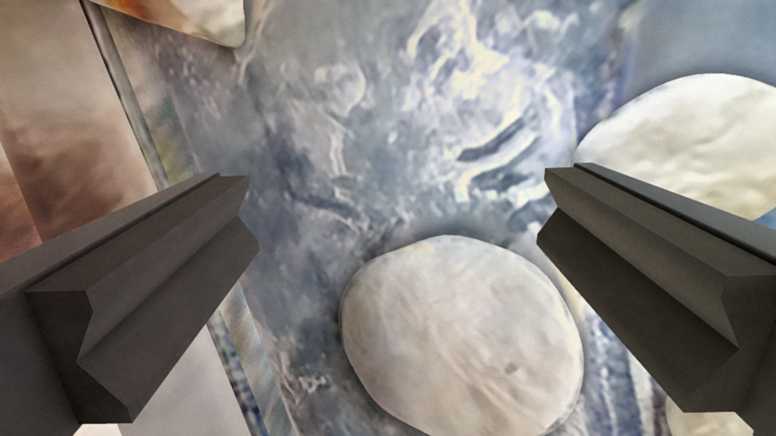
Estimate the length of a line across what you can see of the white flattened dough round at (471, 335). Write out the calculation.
Actual size: about 14.6 cm
Edges: (340, 335), (578, 335)
Size in the image = 578 - 340 = 238 px
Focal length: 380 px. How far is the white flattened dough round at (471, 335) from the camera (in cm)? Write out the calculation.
Distance = focal length * actual size / size in the image = 380 * 14.6 / 238 = 23.3 cm
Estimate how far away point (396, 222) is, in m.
0.244
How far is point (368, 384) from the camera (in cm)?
25.7
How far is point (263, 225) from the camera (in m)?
0.273
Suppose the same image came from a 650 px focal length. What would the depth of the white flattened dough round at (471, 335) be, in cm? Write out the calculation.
Distance = focal length * actual size / size in the image = 650 * 14.6 / 238 = 39.9 cm
